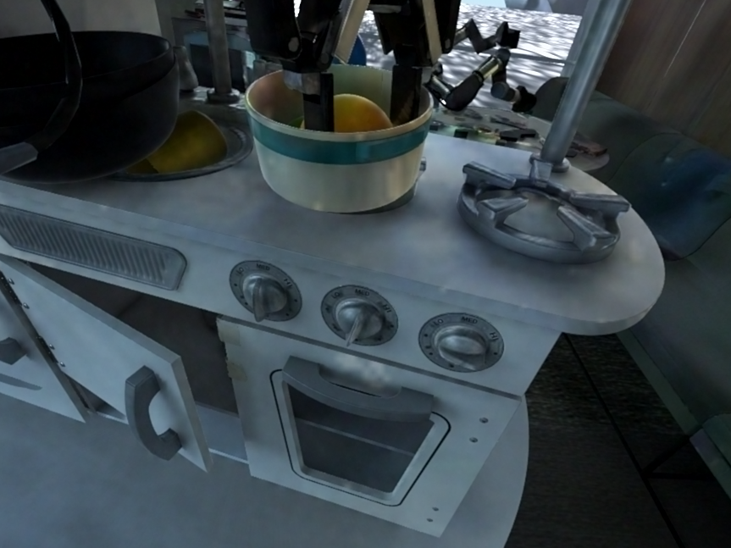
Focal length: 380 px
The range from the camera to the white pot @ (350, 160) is 21.5 cm.
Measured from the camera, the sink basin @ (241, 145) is 37.6 cm away.
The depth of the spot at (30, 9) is 33.8 cm.
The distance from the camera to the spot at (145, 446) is 33.8 cm.
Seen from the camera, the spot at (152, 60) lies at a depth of 25.4 cm.
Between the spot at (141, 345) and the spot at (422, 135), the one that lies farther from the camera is the spot at (141, 345).
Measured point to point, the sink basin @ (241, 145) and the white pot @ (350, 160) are 20.9 cm apart.
